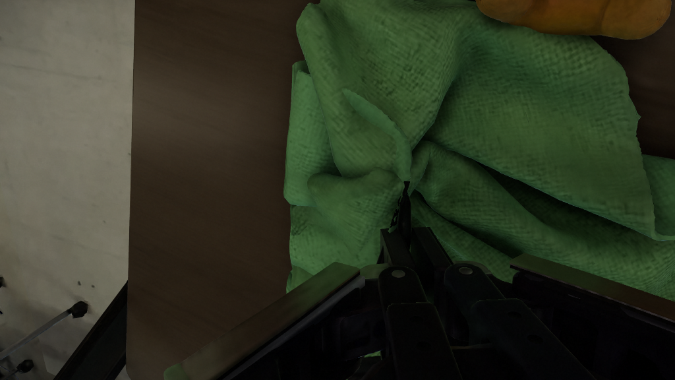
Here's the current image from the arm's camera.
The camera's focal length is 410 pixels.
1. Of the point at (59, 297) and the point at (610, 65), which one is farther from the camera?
The point at (59, 297).
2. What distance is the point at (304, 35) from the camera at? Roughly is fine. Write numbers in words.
Seventeen centimetres.
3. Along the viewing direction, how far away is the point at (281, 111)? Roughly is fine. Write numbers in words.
Twenty-three centimetres.
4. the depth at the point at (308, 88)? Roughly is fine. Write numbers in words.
Eighteen centimetres.
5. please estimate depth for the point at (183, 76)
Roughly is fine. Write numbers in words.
Twenty-four centimetres.
